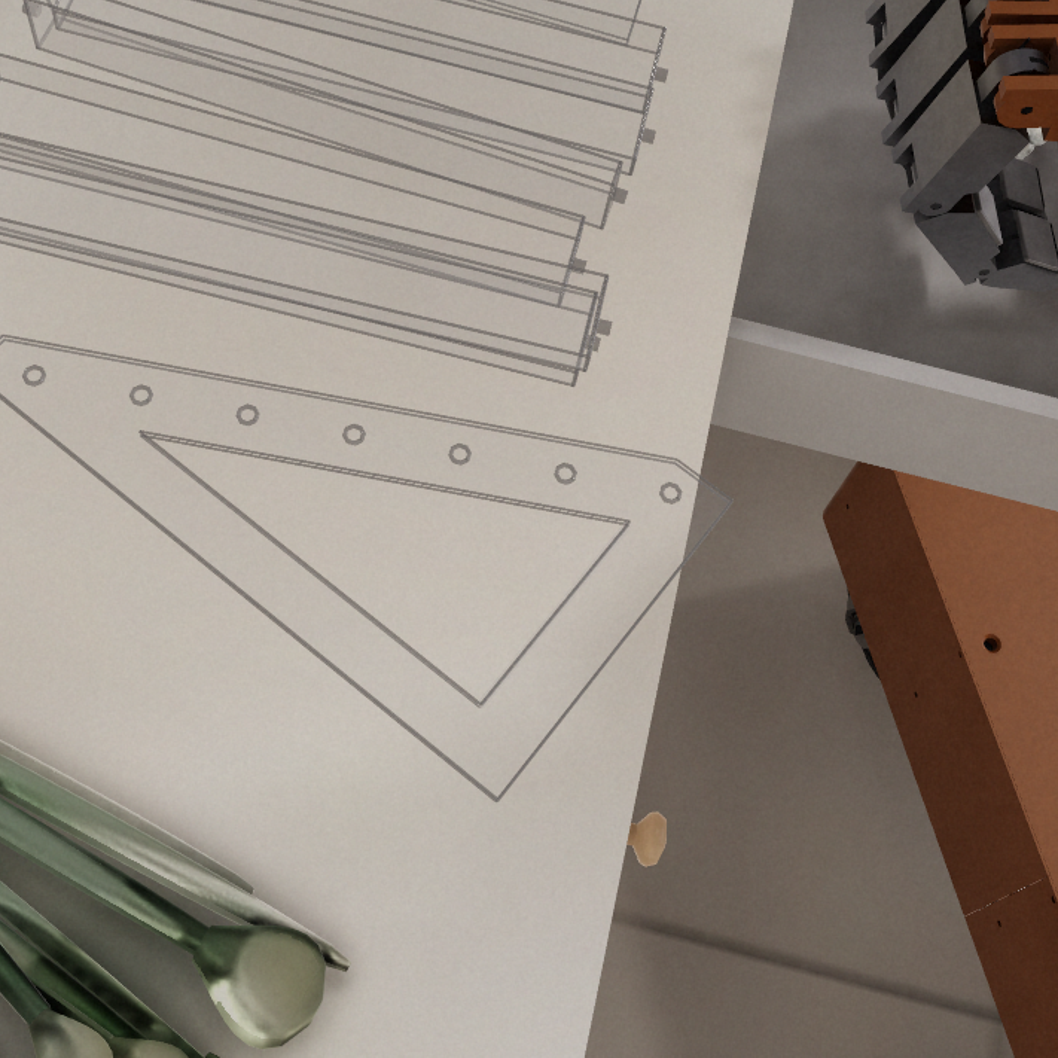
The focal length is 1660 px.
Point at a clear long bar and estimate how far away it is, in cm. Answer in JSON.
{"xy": [283, 264], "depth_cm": 64.2}
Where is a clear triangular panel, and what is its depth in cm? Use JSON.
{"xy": [118, 412], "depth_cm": 61.8}
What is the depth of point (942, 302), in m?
0.81
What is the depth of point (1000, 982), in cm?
109.7
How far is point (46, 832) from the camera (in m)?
0.54
